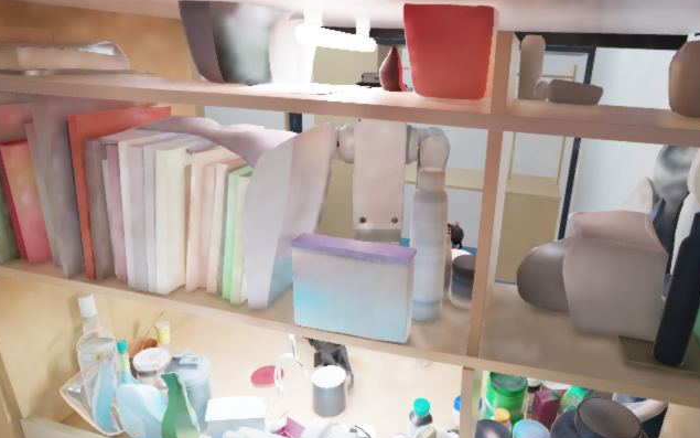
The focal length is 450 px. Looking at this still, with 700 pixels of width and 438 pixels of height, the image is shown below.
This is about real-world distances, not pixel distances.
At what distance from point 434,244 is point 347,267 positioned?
146 mm

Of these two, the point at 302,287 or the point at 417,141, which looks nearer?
the point at 302,287

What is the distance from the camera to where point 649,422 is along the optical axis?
93.3 cm

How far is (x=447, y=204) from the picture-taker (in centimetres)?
71.8

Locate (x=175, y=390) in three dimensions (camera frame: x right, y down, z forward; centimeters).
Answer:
(-36.2, 36.8, 103.8)

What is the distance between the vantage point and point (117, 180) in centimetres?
86.6

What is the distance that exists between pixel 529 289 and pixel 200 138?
2.186 feet

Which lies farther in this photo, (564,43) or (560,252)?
(564,43)

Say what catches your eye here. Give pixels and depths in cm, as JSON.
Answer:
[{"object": "white box purple lid", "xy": [357, 292], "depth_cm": 71.6}, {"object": "pinkish-grey storage box", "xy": [625, 242], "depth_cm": 67.4}, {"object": "dark grey mug", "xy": [324, 405], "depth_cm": 120.8}, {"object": "book", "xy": [95, 149], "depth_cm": 86.2}, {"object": "pinkish-beige bottle", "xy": [537, 55], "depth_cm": 71.4}, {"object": "dark bottle", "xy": [690, 256], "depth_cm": 55.5}]

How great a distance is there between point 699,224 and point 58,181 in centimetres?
104.3

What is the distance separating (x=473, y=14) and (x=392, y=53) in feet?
0.655

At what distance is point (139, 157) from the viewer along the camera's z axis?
0.808 meters

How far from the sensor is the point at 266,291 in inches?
32.48

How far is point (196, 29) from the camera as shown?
82.2cm

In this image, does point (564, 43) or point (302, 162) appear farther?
point (564, 43)

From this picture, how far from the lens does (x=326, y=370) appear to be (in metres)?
1.272

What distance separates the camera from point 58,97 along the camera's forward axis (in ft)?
2.858

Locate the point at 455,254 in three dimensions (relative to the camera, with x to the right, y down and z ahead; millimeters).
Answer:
(222, 73, 905)
